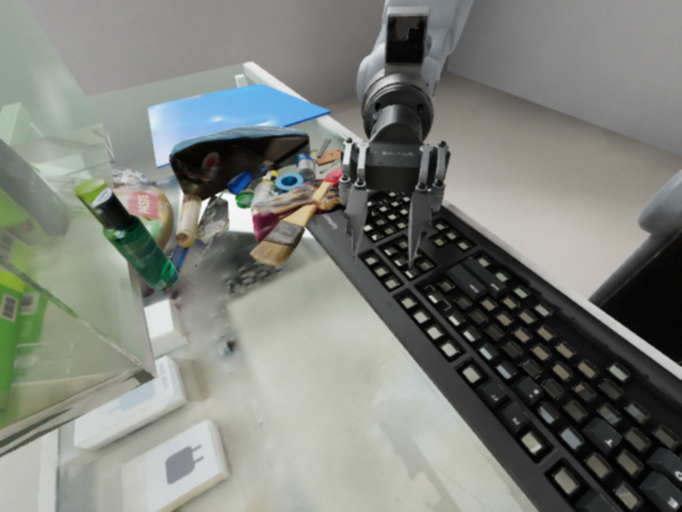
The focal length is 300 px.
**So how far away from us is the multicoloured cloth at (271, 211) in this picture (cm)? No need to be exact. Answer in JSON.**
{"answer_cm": 39}

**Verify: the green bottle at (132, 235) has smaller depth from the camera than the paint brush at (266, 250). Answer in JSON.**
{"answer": true}

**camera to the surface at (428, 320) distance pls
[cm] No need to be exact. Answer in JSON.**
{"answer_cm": 29}

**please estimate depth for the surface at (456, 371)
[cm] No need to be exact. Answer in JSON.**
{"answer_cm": 25}

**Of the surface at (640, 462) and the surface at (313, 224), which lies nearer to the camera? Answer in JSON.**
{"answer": "surface at (640, 462)"}

